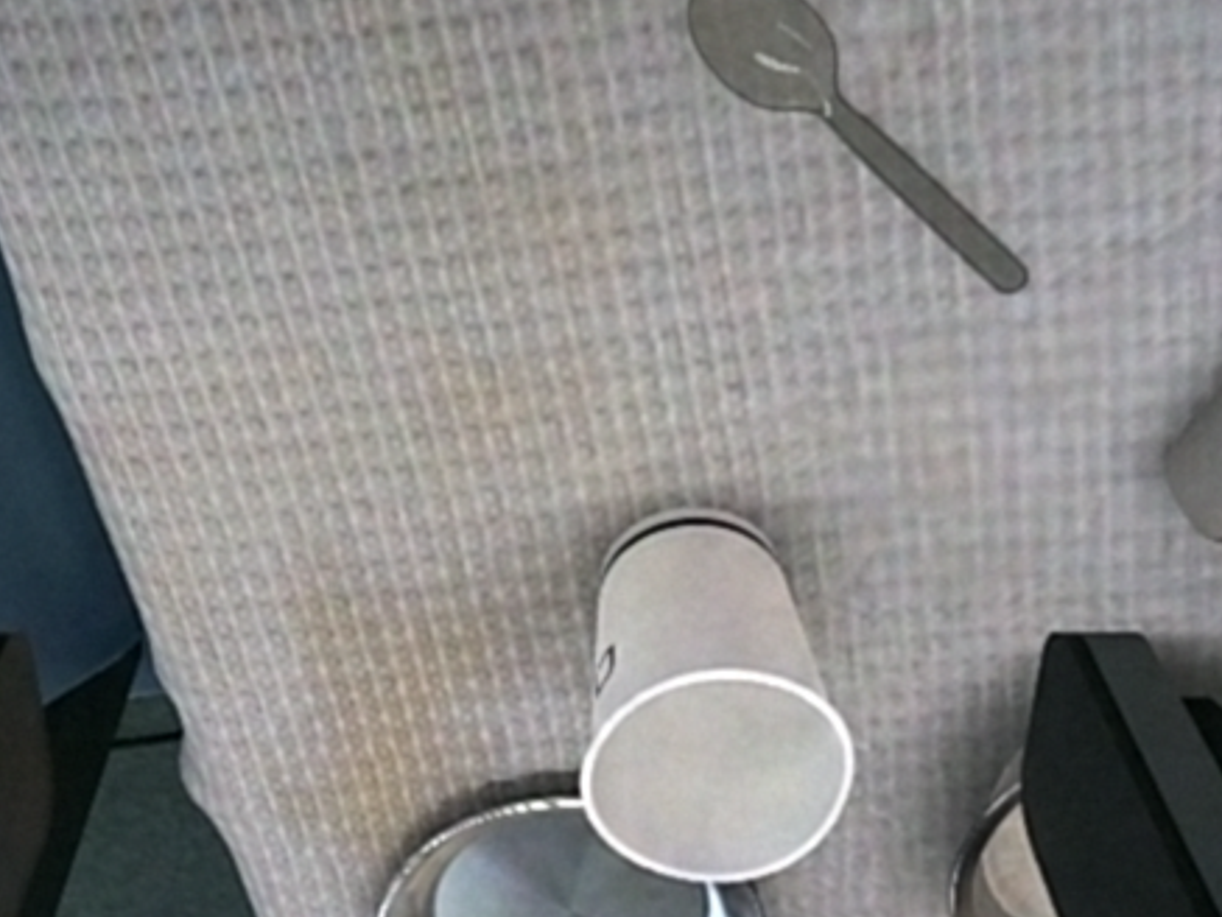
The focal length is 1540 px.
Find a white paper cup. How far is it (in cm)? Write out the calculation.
Pixel: (680, 647)
Edge pixels: (706, 880), (742, 520)
Size in pixels = sqrt((742 - 706)^2 + (880 - 520)^2) = 362 px
True size: about 10.3 cm
Distance from the camera = focal length * true size / size in pixels = 1540 * 10.3 / 362 = 43.8 cm
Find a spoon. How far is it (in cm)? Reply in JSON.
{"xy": [778, 32], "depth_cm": 40.3}
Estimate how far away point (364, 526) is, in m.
0.479
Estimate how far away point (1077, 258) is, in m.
0.437
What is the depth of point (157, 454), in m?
0.466
